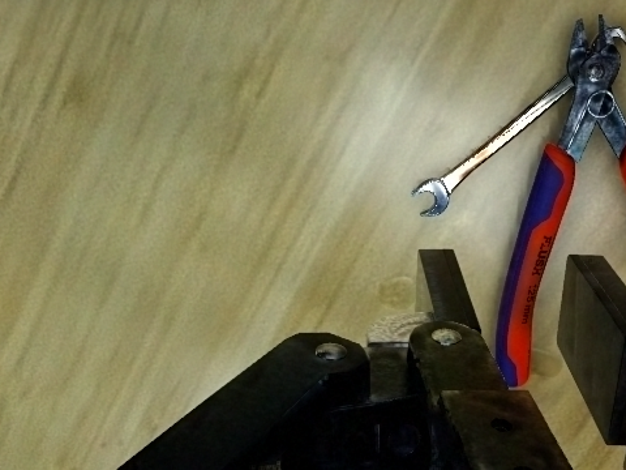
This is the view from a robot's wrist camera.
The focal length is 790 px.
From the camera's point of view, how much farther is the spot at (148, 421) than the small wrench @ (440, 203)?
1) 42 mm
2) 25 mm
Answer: 1)
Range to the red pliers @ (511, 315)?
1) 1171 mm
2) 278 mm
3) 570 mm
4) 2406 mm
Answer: 2)
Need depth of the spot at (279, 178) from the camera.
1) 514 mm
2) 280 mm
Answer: 2)
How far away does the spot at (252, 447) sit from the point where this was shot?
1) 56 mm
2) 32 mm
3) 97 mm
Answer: 3)
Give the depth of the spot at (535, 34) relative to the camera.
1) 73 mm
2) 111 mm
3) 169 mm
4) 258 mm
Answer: 4)
